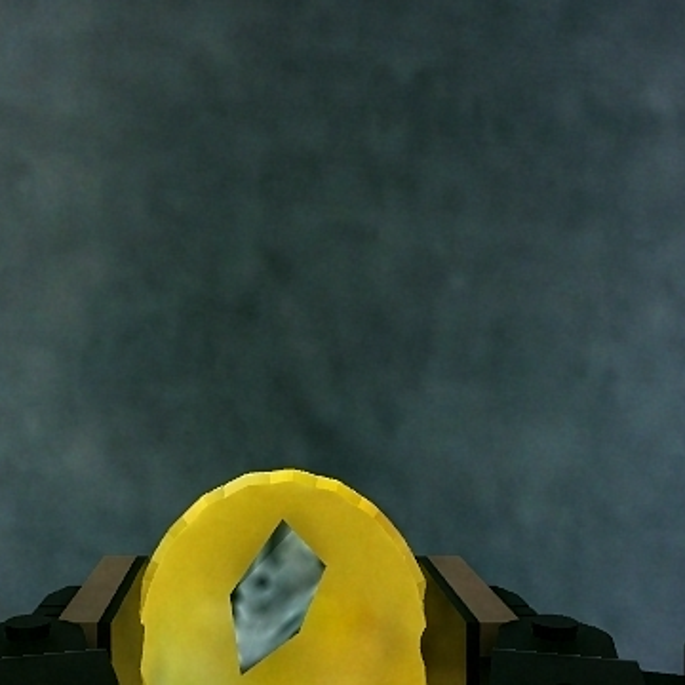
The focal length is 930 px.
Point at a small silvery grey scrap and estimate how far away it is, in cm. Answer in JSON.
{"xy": [267, 617], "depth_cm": 15.1}
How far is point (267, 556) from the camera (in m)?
0.148
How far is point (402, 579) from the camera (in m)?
0.142
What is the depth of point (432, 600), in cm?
12.9
